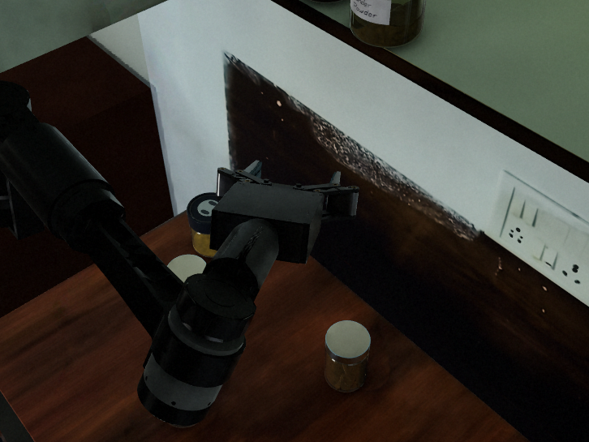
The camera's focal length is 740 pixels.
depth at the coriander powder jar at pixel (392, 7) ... 758 millimeters
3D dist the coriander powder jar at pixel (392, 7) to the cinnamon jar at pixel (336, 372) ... 694 millimeters
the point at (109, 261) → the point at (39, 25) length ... 360 millimeters
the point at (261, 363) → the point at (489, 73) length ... 758 millimeters
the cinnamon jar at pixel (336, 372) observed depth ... 1260 millimeters
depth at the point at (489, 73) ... 766 millimeters
